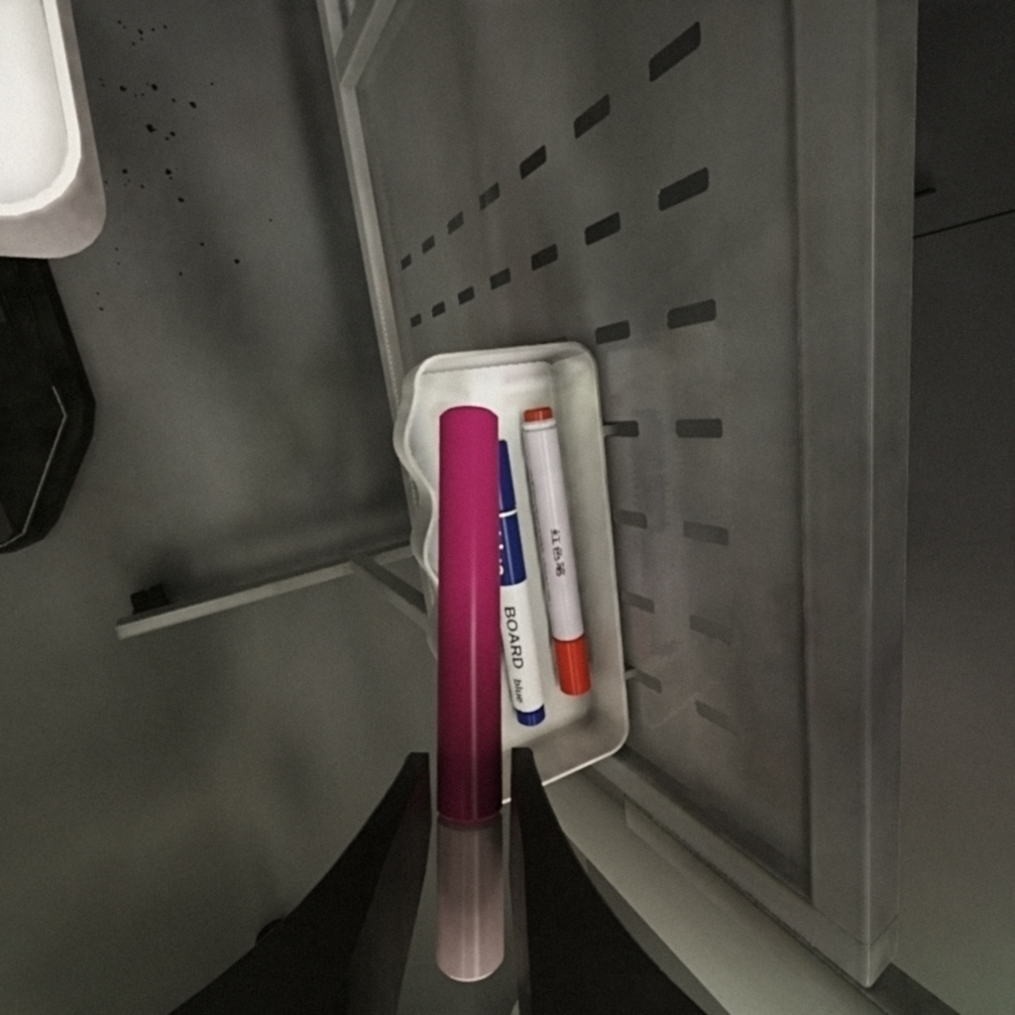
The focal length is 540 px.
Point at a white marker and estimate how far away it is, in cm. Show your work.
Location: (561, 592)
Edge pixels: (537, 407), (568, 640)
Size in the image = √((568 − 537)² + (640 − 407)²) = 235 px
Actual size ≈ 11.1 cm
Depth = focal length × actual size / size in the image = 540 × 11.1 / 235 = 25.5 cm
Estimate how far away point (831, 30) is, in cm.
12.5
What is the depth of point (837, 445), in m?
0.145
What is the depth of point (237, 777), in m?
0.767
